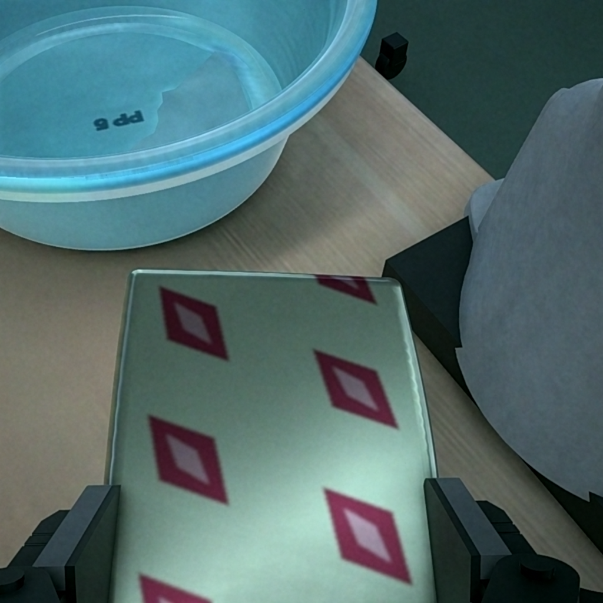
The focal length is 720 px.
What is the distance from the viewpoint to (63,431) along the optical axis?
0.284 meters

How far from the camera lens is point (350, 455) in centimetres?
15.3

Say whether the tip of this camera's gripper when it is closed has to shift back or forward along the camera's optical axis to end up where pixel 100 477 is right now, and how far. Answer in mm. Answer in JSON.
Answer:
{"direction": "forward", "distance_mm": 125}

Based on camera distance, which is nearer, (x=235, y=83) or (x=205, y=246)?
(x=205, y=246)

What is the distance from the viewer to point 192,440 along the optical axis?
0.152 metres

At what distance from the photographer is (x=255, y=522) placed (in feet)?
0.473

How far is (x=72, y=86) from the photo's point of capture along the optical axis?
0.384m

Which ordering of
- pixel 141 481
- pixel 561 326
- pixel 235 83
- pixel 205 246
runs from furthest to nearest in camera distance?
pixel 235 83 > pixel 205 246 > pixel 561 326 > pixel 141 481

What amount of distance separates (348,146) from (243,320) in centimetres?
22.7

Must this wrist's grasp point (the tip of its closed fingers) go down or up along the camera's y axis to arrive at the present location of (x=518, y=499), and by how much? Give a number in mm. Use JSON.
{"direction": "down", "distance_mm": 29}

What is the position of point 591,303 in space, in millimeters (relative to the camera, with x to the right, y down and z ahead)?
(87, 1, 216)

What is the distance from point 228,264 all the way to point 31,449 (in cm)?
11.5

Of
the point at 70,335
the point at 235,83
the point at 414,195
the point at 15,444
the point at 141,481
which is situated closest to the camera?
the point at 141,481

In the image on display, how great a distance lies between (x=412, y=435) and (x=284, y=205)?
21.2cm

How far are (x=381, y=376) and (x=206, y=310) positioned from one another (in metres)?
0.044

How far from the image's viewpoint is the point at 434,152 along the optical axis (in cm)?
37.7

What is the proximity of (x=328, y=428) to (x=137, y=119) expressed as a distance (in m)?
0.265

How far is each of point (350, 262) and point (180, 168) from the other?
115 mm

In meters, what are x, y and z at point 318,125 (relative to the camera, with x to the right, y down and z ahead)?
(0.009, -0.094, 0.384)

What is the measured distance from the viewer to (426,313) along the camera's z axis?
0.974 ft

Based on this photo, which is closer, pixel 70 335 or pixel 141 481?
pixel 141 481

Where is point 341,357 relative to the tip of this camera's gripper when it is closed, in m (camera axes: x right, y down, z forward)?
(0.015, -0.034, 0.016)

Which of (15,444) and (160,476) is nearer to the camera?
(160,476)

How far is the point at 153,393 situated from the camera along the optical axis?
0.157m

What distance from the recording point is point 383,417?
0.521 ft

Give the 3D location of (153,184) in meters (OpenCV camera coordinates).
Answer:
(-0.050, -0.040, 0.246)

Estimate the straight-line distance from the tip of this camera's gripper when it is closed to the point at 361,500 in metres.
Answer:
0.019
